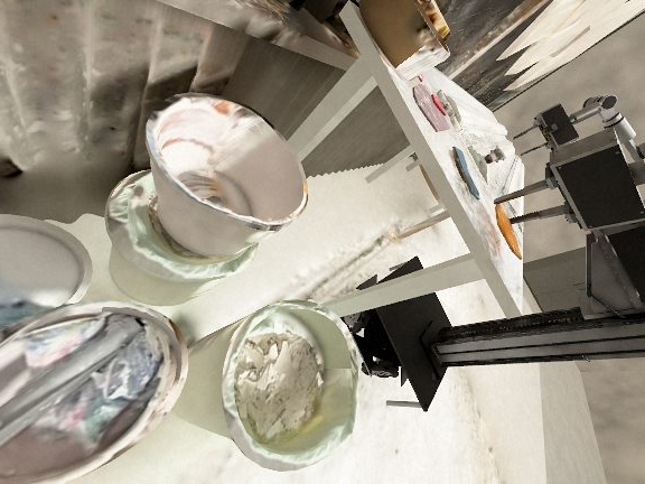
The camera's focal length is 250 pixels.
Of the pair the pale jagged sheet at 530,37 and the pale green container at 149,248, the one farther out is the pale jagged sheet.
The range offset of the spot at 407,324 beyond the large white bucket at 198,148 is 45.4 cm.
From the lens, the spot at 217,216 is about 40.8 cm away.
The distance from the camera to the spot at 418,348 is 100.8 cm.
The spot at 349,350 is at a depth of 57.8 cm.
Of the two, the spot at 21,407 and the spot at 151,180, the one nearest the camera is the spot at 21,407.
